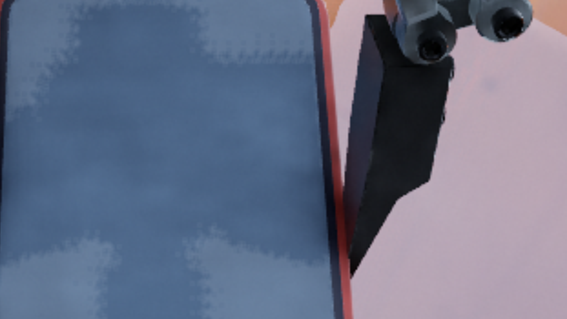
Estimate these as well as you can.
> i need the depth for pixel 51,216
About 9.6 inches.
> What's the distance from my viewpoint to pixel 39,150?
That's 9.8 inches.
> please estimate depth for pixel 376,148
It's 9.0 inches away.
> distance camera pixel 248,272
Somewhere near 9.6 inches.
